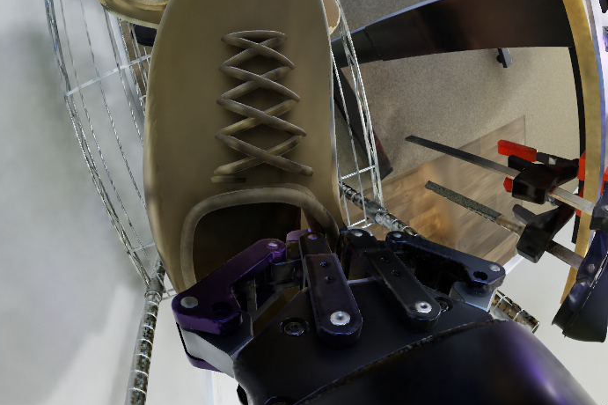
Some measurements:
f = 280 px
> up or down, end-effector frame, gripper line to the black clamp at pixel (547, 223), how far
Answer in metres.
down: 0.044
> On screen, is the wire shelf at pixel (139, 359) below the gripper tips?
yep
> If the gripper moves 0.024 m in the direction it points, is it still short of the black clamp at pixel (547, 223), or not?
yep
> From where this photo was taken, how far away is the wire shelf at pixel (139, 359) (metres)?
0.247
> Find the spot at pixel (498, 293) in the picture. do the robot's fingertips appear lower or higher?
higher
